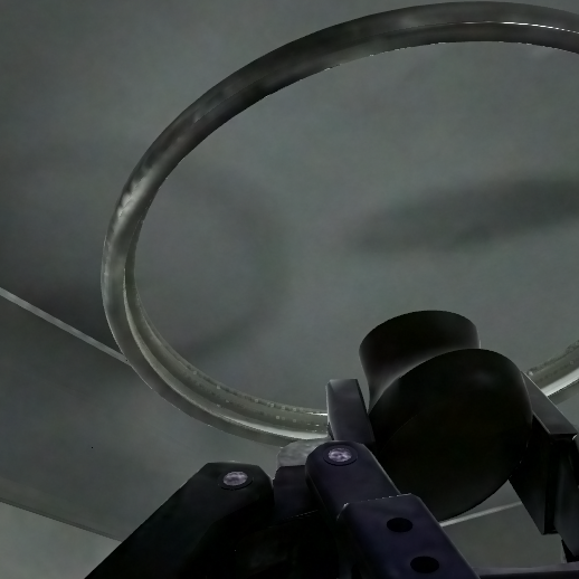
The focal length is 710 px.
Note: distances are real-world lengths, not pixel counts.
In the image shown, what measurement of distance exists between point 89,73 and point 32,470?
195 mm

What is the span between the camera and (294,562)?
0.118 meters

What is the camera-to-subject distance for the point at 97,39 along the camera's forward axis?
0.274 meters

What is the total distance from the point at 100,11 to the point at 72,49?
0.020 meters

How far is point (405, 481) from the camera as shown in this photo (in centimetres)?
14.9

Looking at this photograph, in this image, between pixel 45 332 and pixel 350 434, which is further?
pixel 45 332

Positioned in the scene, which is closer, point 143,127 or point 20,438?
point 143,127

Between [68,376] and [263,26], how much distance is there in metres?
0.224

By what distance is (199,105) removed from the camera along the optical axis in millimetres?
132

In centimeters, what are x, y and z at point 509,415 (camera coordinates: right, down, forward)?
(4.2, 2.4, 13.2)

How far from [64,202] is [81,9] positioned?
0.326 ft

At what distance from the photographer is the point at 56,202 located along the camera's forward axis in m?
0.337

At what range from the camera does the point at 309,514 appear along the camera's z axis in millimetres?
117

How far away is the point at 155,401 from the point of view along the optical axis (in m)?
0.444

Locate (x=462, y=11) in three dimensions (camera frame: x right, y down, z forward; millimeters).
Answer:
(29, -47, 121)

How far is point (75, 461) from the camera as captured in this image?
0.377 metres

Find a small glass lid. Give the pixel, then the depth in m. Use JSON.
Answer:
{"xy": [452, 211], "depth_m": 0.143}

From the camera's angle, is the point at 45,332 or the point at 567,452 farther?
the point at 45,332
